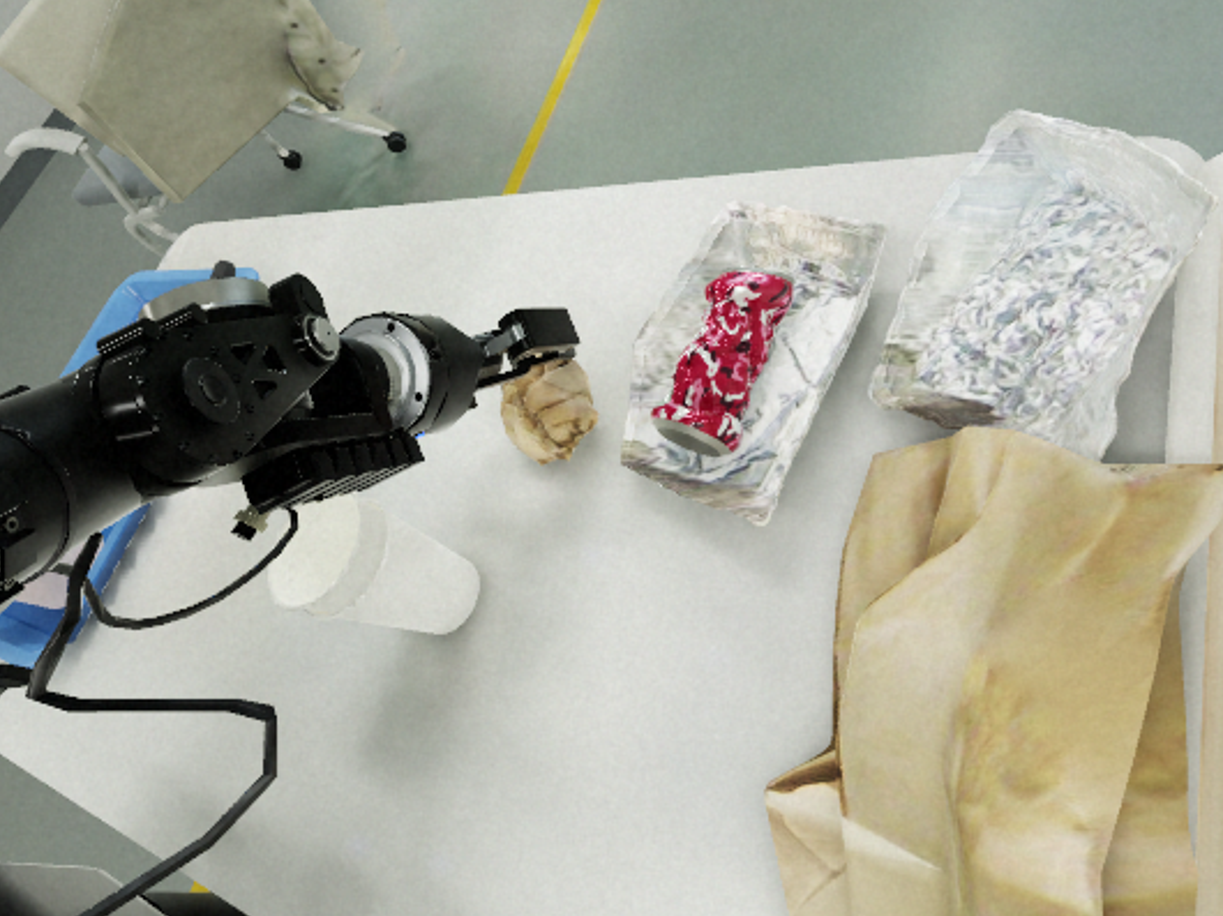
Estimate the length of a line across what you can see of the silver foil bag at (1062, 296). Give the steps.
Physical size ≈ 14.7 cm
Opposite edges: (920, 233), (1142, 332)
Apparent size = sqrt((1142 - 920)^2 + (332 - 233)^2) = 243 px
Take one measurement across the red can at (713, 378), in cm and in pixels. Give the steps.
Physical size ≈ 12.9 cm
Opposite edges: (688, 449), (754, 267)
Apparent size = sqrt((754 - 688)^2 + (449 - 267)^2) = 194 px
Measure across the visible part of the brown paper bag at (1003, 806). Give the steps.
Physical size ≈ 19.3 cm
Opposite edges: (766, 803), (1188, 810)
Apparent size = sqrt((1188 - 766)^2 + (810 - 803)^2) = 422 px
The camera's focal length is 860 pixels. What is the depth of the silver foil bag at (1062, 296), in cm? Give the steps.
Distance = focal length * physical size / apparent size = 860 * 14.7 / 243 = 52.0 cm
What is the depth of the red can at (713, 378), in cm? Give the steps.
Distance = focal length * physical size / apparent size = 860 * 12.9 / 194 = 57.2 cm
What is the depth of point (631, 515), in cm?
59.4
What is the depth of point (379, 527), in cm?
54.7
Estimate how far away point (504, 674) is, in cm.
57.9
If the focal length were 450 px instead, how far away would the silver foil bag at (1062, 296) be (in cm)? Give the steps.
Distance = focal length * physical size / apparent size = 450 * 14.7 / 243 = 27.2 cm
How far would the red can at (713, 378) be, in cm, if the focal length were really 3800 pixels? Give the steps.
Distance = focal length * physical size / apparent size = 3800 * 12.9 / 194 = 252.7 cm
